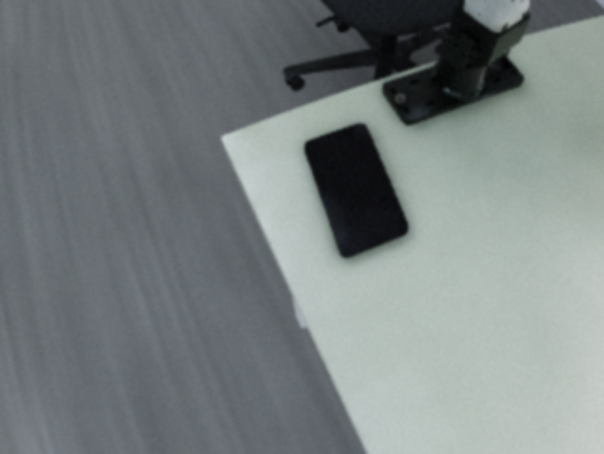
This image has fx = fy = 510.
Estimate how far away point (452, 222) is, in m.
0.55
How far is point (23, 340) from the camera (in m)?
1.29
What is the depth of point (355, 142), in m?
0.59
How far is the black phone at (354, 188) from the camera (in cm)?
59.6
